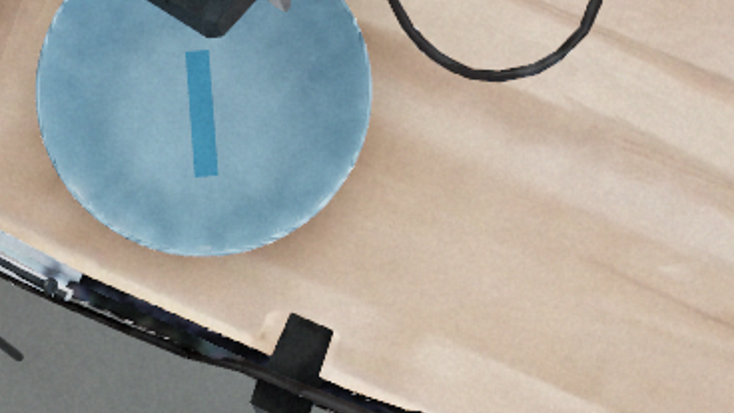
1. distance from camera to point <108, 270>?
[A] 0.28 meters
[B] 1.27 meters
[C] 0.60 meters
B
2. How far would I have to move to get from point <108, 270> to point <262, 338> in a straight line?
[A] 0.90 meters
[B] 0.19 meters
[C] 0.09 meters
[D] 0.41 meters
C
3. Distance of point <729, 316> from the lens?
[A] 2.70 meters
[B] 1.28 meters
B
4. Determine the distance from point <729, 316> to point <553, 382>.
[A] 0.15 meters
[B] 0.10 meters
B
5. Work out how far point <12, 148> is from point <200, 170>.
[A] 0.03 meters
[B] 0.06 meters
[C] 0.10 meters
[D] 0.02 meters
C
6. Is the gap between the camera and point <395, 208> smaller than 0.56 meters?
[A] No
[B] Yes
A
